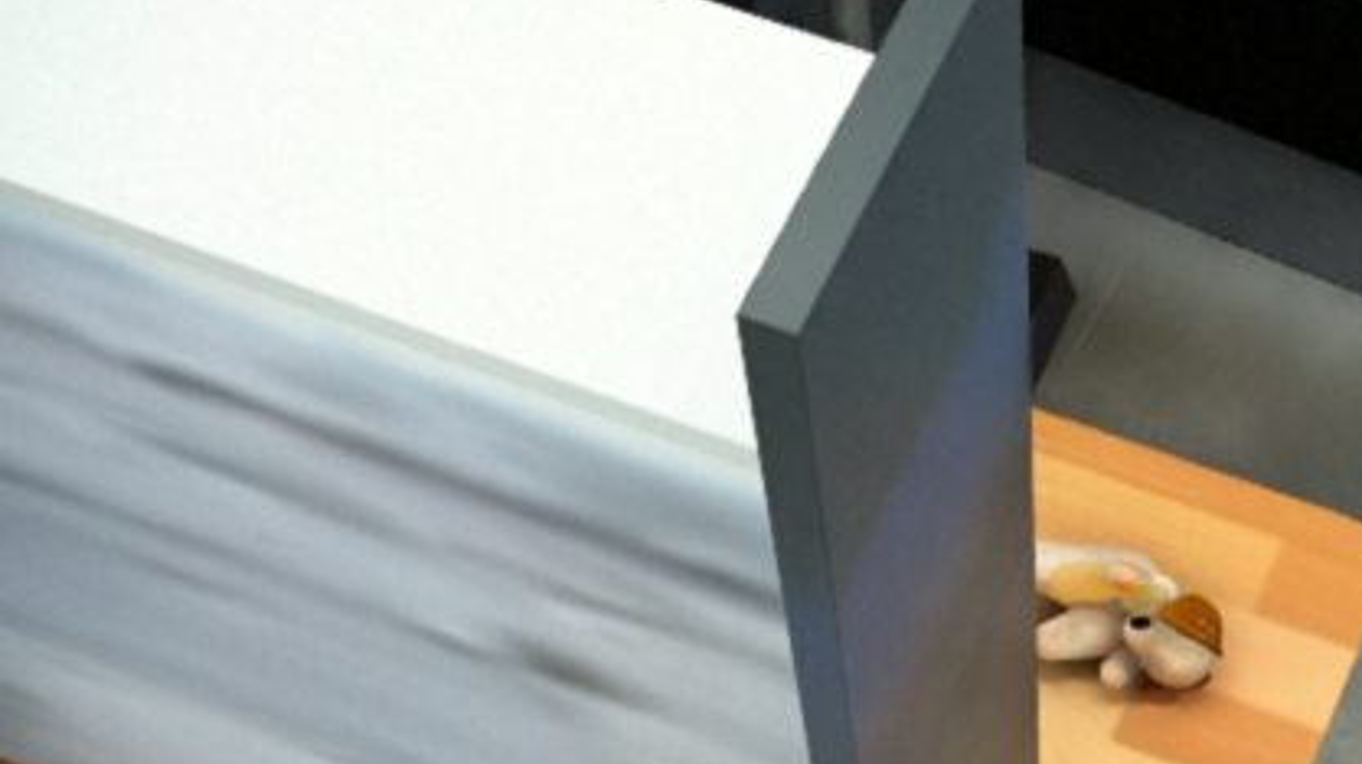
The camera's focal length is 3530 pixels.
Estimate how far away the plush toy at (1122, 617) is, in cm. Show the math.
True size ~ 5.1 cm
Endpoints: (1060, 613), (1221, 625)
Apparent size = sqrt((1221 - 1060)**2 + (625 - 613)**2) = 161 px
Distance = focal length * true size / apparent size = 3530 * 5.1 / 161 = 111.8 cm
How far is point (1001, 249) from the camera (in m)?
0.66
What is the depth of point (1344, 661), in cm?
113.1
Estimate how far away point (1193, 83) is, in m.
1.93
